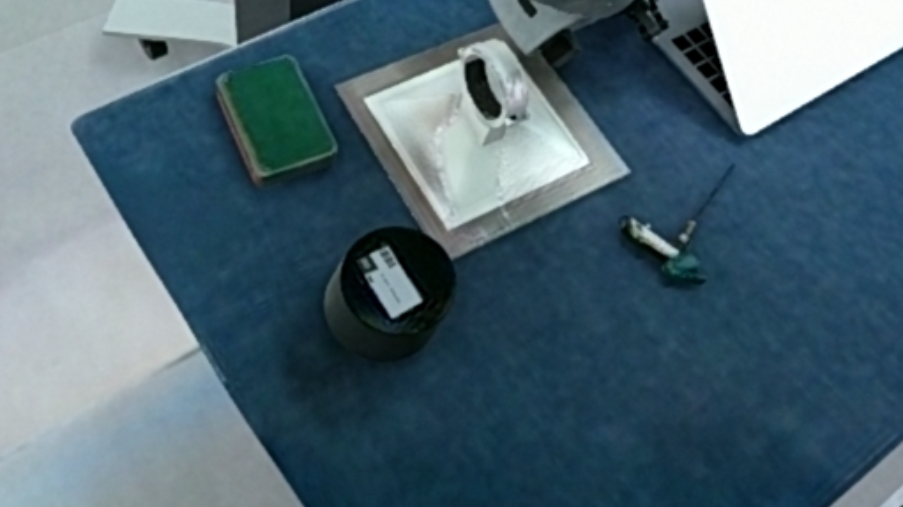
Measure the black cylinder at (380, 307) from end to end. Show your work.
Actual span ≈ 10.8 cm
Edge pixels: (353, 352), (427, 234)
Apparent span = √((427 - 353)² + (352 - 234)²) = 139 px
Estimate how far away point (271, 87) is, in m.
0.783
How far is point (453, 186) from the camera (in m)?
0.766
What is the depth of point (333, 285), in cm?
66.9
